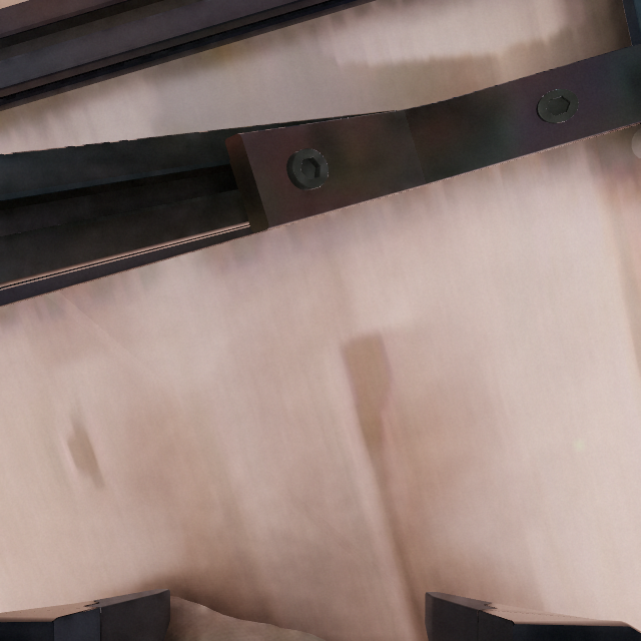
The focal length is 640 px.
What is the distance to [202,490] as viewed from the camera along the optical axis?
0.696 ft

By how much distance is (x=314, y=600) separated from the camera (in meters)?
0.219

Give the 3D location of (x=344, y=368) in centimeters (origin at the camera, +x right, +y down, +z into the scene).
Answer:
(0.8, 1.5, 20.7)

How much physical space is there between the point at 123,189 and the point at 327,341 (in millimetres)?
99

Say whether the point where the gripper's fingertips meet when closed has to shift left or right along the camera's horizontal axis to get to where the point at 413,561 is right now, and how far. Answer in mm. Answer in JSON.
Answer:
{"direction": "right", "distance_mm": 39}

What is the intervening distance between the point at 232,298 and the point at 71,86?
0.258ft

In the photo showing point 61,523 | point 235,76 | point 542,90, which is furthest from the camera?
point 61,523

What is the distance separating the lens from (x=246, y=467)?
8.32 inches

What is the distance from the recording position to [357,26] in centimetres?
19.1

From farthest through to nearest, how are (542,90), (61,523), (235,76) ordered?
1. (61,523)
2. (235,76)
3. (542,90)

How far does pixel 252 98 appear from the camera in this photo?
194 mm

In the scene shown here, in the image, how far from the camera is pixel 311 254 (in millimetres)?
201

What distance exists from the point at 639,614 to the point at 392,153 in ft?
0.601

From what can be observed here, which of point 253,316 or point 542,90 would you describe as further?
point 253,316

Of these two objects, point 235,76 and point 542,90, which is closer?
point 542,90

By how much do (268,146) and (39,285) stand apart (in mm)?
89

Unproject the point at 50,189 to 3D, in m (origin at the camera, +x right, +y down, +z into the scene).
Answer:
(-0.045, -0.022, 0.105)

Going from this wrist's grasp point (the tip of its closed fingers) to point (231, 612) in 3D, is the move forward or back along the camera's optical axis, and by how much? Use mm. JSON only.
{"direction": "forward", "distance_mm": 20}

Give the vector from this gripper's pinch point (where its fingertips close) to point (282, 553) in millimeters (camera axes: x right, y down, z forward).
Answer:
(-6, -10, 17)

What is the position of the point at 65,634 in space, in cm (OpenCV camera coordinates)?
(-5.4, 6.6, 13.4)

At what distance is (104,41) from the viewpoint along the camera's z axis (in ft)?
0.564

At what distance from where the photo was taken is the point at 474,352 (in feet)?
0.679

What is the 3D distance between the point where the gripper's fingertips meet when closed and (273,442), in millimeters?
51

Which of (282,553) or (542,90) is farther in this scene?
(282,553)

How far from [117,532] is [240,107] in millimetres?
144

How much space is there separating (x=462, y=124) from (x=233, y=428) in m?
0.117

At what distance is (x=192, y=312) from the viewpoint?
20.3 cm
